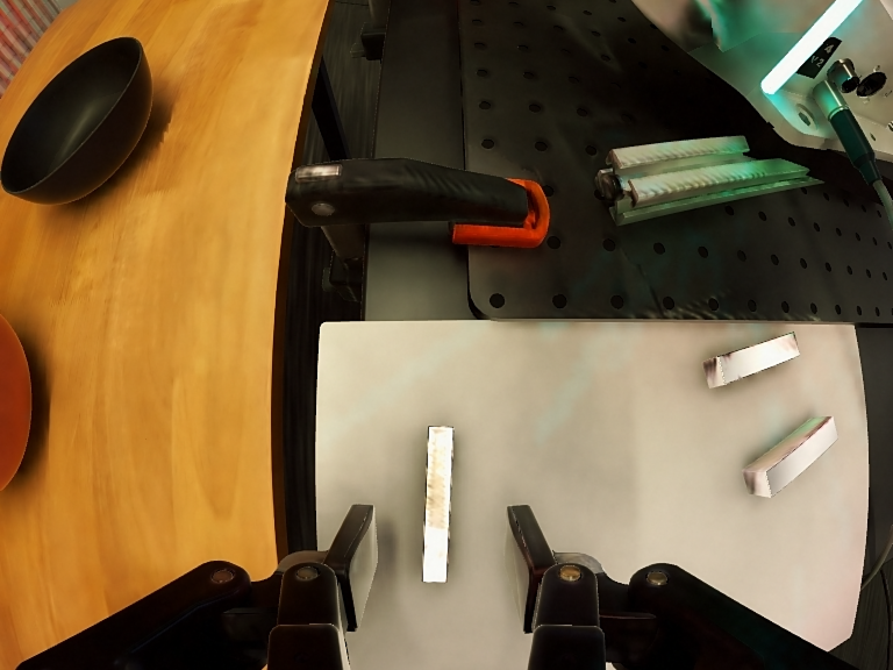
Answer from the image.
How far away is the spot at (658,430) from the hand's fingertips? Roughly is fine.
4 inches
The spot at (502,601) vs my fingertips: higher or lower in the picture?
Lower
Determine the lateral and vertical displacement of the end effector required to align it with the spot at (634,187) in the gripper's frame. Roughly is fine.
Right: 3 inches, then up: 5 inches
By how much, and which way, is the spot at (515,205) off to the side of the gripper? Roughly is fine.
Right: 1 inch
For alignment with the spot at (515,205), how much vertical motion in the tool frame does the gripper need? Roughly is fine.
Up: 4 inches
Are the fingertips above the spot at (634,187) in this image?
No
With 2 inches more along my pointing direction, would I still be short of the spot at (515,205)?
No
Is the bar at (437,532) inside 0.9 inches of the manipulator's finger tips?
Yes
